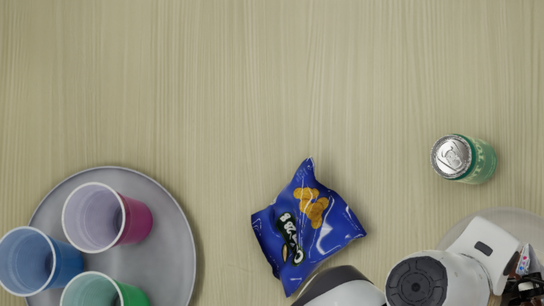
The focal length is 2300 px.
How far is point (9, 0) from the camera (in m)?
3.179
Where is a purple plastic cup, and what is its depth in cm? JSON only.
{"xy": [121, 219], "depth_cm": 308.8}
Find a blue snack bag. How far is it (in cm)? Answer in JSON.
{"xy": [292, 243], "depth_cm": 295.7}
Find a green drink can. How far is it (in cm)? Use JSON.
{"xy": [467, 160], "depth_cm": 280.6}
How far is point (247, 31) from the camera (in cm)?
303.9
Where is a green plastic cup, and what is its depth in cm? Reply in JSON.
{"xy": [84, 299], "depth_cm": 302.4}
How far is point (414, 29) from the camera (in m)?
2.950
